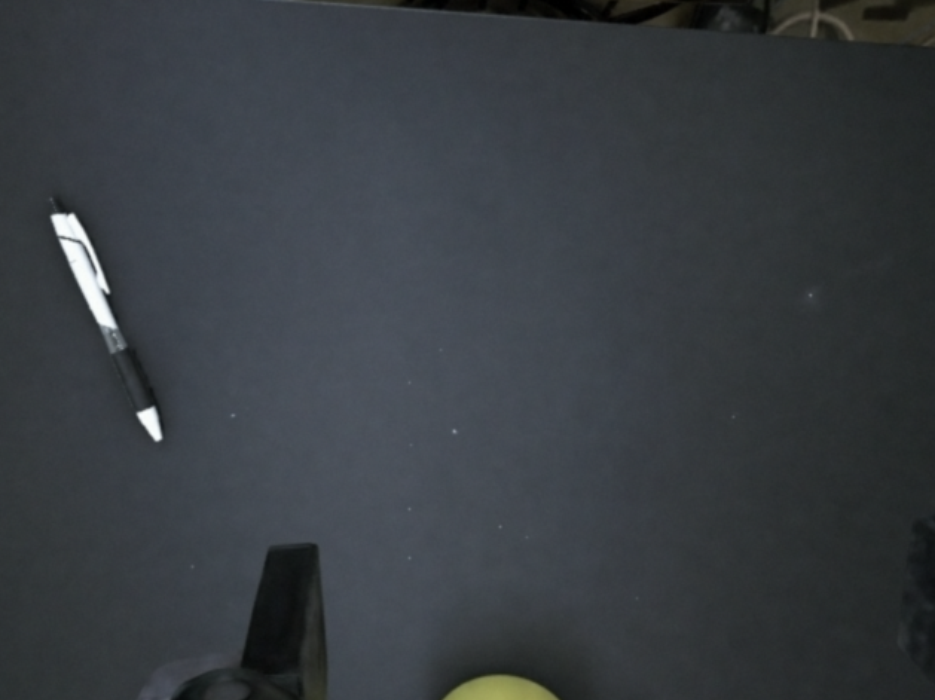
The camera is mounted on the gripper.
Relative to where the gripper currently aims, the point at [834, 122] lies nineteen centimetres right and five centimetres up.
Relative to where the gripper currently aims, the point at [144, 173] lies fifteen centimetres left and two centimetres up.
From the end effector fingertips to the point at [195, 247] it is forty-three centimetres.
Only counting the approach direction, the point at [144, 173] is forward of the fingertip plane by forty-two centimetres.
